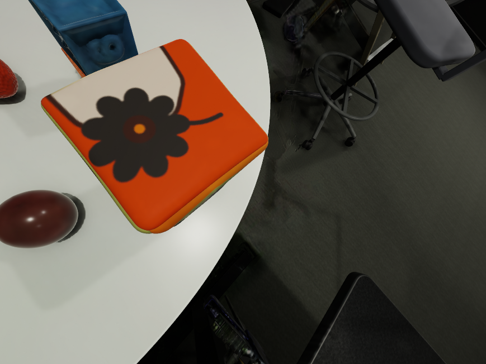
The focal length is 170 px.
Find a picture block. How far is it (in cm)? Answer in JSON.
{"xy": [138, 105], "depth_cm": 7.7}
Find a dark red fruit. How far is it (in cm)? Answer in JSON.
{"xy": [35, 229], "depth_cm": 14.2}
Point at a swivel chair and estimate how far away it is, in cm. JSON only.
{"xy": [419, 20], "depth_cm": 67.9}
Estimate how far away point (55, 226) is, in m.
0.151
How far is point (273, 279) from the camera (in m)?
0.966
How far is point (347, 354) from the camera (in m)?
0.209
